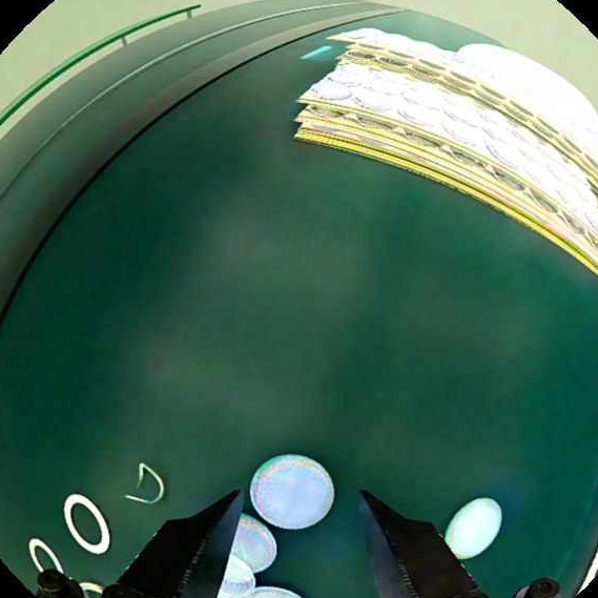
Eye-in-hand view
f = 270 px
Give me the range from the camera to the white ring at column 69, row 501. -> approx. 7.7 cm
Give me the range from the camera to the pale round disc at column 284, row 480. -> approx. 8.5 cm
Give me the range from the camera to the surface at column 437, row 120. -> approx. 14.9 cm
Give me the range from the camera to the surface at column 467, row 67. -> approx. 18.0 cm
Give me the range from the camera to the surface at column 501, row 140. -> approx. 14.9 cm
